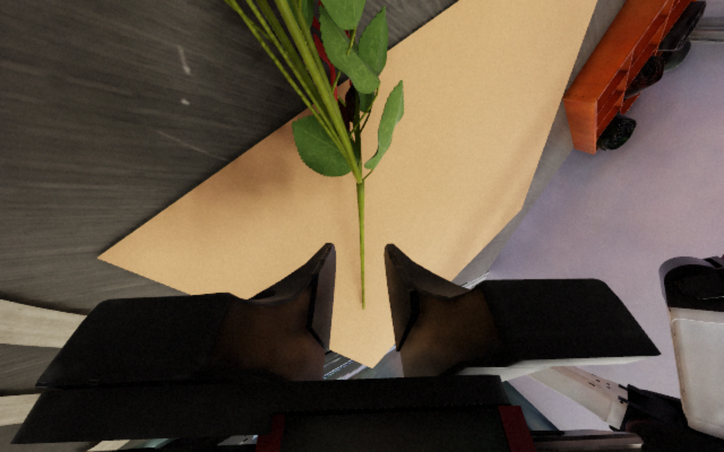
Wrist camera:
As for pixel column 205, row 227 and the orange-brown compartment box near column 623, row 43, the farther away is the orange-brown compartment box near column 623, row 43.
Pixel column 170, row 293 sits 165 mm from the camera.
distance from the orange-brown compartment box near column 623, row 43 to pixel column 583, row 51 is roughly 60 mm
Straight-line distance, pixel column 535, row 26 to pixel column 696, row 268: 397 mm.
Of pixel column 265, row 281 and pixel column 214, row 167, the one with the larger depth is pixel column 265, row 281.
